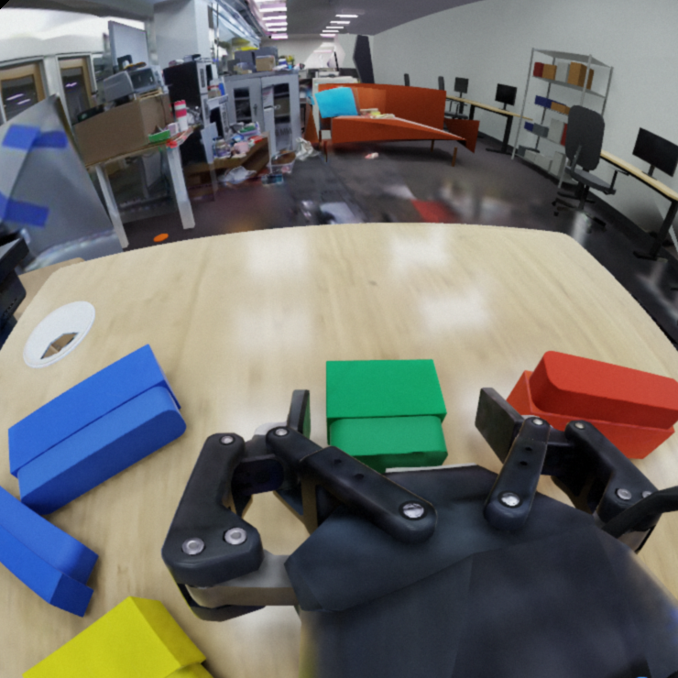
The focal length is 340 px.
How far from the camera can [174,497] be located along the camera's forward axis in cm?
15.8

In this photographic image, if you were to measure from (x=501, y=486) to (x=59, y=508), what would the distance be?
0.235 m

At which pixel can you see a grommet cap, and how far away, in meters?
(72, 324), 0.257 meters

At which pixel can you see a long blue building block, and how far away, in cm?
(87, 454), 14.0 cm

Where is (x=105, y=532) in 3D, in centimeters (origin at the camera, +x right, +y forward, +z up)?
(-13.4, 13.6, -10.9)

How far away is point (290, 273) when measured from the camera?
0.308 meters

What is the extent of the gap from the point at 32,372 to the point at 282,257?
0.898ft

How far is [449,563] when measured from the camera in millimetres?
58

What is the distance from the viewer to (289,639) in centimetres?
10.9

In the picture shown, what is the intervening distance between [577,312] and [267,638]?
364mm

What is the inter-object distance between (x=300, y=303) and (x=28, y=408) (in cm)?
25.5

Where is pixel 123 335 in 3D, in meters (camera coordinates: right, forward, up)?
(-0.186, 0.249, 0.005)

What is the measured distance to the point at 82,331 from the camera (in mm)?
250

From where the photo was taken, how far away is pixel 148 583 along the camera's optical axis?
0.121 meters

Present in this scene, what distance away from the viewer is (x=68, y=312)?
0.270 metres

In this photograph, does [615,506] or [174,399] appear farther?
[174,399]

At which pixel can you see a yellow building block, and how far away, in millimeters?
(152, 654), 76 millimeters

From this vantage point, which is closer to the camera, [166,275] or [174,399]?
[174,399]

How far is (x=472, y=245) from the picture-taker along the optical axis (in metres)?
0.361

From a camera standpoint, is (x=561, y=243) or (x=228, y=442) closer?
(x=228, y=442)
